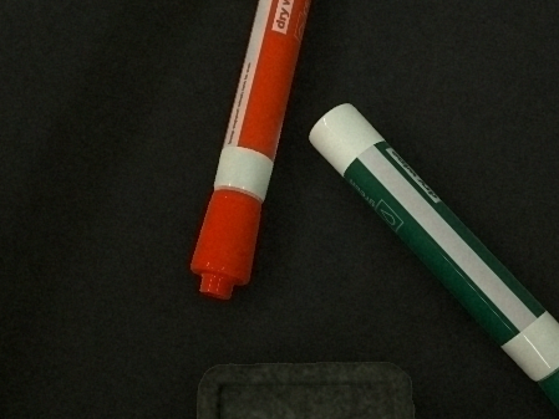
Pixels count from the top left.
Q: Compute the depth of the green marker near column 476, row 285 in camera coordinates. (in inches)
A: 7.2 in
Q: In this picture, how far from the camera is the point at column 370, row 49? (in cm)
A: 22.7 cm
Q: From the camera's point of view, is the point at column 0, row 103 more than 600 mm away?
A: no
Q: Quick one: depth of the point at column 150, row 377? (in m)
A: 0.193 m
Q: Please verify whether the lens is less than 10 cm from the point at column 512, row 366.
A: no
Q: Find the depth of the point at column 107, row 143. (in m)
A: 0.224 m
